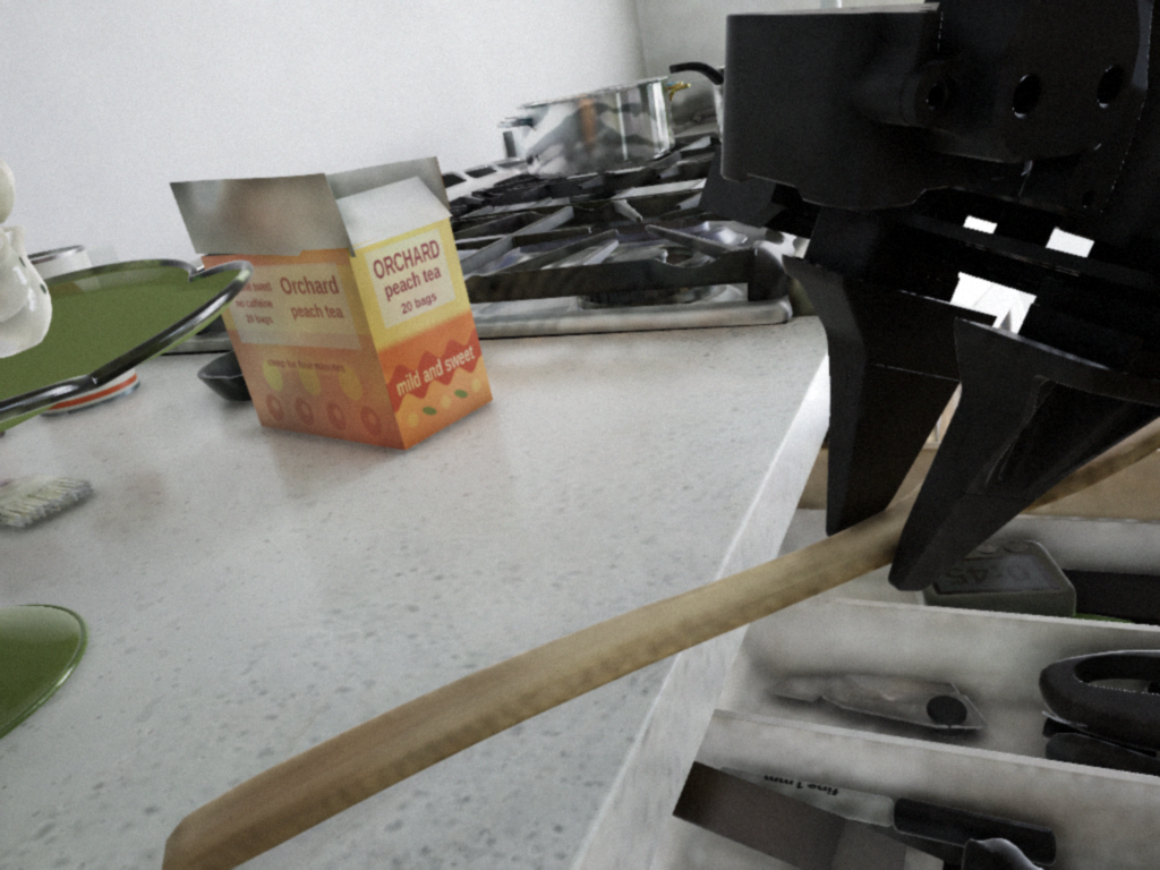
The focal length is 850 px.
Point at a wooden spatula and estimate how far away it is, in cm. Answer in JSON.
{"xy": [619, 646], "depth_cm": 19.3}
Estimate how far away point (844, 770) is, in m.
0.361
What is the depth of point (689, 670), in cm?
25.7
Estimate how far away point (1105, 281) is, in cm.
17.7
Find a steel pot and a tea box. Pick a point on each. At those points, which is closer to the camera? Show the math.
Steel pot: at (614, 112), depth ~ 104.8 cm
Tea box: at (339, 248), depth ~ 40.2 cm
Comparison: 40.2 < 104.8
Answer: tea box
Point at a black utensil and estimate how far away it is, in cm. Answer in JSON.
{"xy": [1064, 691], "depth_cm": 35.8}
